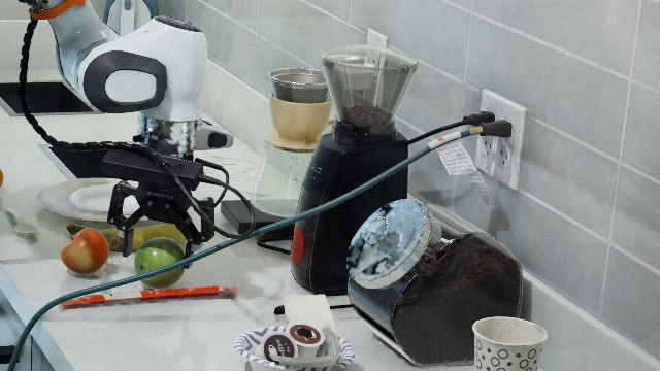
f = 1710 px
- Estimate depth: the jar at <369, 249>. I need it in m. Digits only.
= 2.21
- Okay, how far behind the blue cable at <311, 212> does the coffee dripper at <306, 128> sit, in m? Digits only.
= 0.40
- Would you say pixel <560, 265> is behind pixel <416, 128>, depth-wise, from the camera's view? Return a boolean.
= false
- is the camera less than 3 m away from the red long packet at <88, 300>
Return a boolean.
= true
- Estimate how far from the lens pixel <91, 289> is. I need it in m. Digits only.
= 2.26
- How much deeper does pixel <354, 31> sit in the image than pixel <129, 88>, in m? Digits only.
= 0.50
